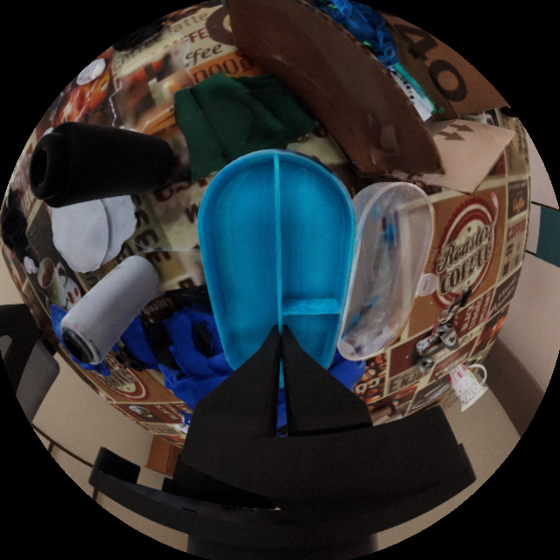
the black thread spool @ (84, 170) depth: 0.04 m
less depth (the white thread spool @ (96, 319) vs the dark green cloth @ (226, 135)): The white thread spool
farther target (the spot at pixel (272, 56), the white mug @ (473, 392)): The white mug @ (473, 392)
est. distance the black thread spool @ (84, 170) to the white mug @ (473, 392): 0.65 m
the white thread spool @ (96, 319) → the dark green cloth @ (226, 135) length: 0.15 m
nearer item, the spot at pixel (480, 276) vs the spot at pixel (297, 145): The spot at pixel (297, 145)
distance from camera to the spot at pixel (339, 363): 0.16 m
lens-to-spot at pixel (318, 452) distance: 0.03 m
